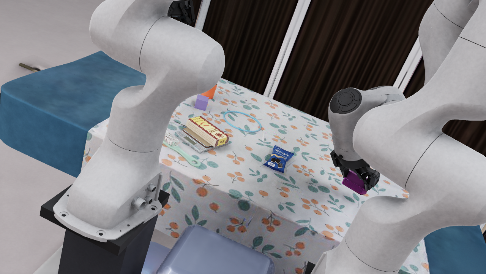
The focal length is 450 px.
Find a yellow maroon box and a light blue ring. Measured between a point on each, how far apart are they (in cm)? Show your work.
Yellow maroon box: pixel (196, 125), depth ≈ 127.3 cm
Light blue ring: pixel (237, 112), depth ≈ 152.8 cm
Difference in the image plane ≈ 12.5 cm
Depth difference = 152.8 - 127.3 = 25.5 cm
Total distance = sqrt(difference in the image plane^2 + depth difference^2) = sqrt(12.5^2 + 25.5^2) = 28.4 cm
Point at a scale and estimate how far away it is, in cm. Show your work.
Location: (190, 142)
Edge pixels: (174, 135), (219, 147)
Apparent span = sqrt((219 - 174)^2 + (147 - 135)^2) = 47 px
Actual span ≈ 12.9 cm
Depth = focal length * actual span / apparent span = 450 * 12.9 / 47 = 123.5 cm
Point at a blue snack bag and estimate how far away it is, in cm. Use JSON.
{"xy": [280, 158], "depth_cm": 129.1}
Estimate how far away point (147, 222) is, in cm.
92.4
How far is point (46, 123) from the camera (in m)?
1.186
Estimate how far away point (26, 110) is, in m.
1.187
